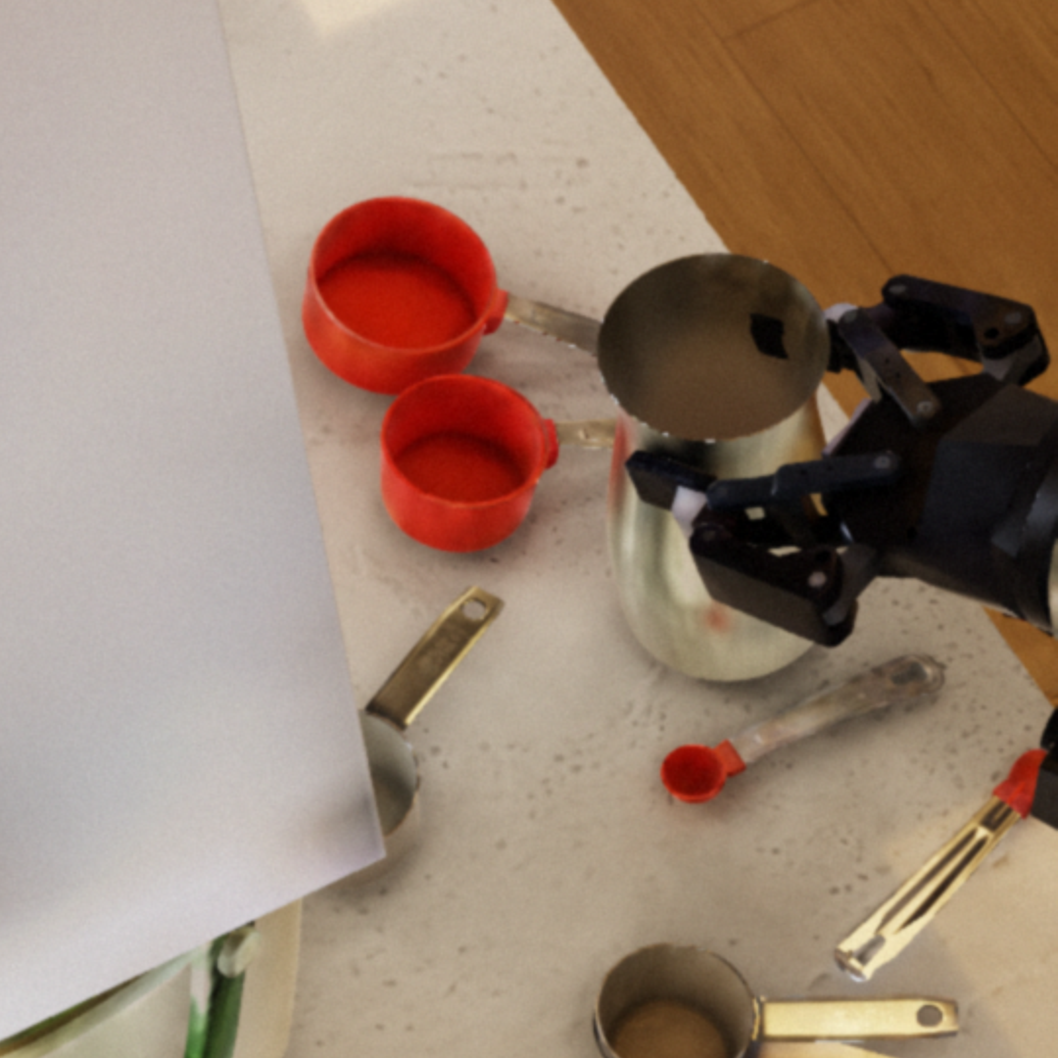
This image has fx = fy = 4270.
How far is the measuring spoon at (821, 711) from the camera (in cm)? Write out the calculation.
Physical span: about 11.2 cm
Edges: (666, 786), (934, 658)
Apparent span = sqrt((934 - 666)^2 + (786 - 658)^2) = 297 px
Distance from the camera = focal length * physical span / apparent span = 4270 * 11.2 / 297 = 161.0 cm
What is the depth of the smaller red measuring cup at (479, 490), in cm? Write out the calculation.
Physical span: about 6.6 cm
Edges: (459, 552), (513, 388)
Apparent span = sqrt((513 - 459)^2 + (552 - 388)^2) = 173 px
Distance from the camera = focal length * physical span / apparent span = 4270 * 6.6 / 173 = 162.9 cm
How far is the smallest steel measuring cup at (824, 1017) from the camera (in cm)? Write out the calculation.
Physical span: about 12.5 cm
Edges: (595, 1017), (958, 1017)
Apparent span = 958 - 595 = 363 px
Distance from the camera = focal length * physical span / apparent span = 4270 * 12.5 / 363 = 147.0 cm
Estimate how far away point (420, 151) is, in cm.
173.4
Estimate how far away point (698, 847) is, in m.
1.540
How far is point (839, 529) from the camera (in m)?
1.436
